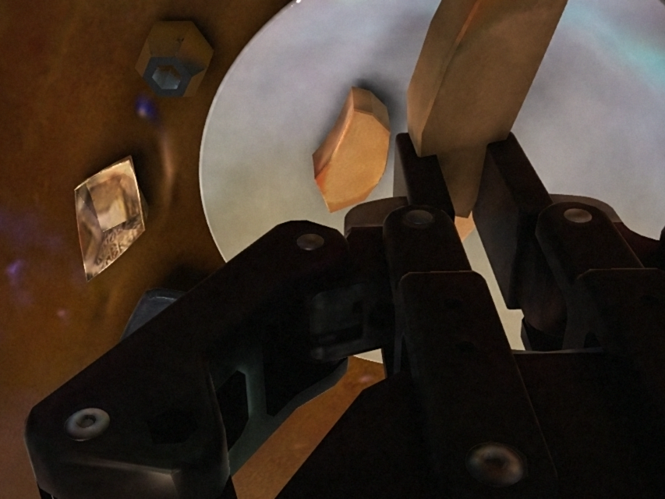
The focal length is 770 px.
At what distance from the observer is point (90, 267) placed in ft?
1.227

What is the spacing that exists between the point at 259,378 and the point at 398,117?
9.26 inches

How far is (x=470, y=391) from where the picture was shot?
0.086m

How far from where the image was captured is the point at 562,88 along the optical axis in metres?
0.318

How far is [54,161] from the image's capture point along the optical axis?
36.0 cm

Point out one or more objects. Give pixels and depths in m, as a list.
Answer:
- wooden block (343, 180): 0.326 m
- hexagonal nut (177, 52): 0.295 m

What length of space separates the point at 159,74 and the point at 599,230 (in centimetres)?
22.5

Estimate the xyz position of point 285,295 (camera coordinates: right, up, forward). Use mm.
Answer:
(-7, -7, 113)

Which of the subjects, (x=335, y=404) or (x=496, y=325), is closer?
(x=496, y=325)

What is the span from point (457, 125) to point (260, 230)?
0.218m

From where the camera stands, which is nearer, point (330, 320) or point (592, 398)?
point (592, 398)

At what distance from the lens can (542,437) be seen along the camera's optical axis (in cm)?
8.1

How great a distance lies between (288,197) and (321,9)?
99 millimetres

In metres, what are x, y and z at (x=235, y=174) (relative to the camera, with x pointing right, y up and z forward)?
(-0.043, 0.033, 0.338)

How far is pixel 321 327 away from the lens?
0.123 meters

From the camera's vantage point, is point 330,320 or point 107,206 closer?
point 330,320

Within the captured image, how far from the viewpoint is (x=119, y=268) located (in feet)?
1.321

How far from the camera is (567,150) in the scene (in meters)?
0.338
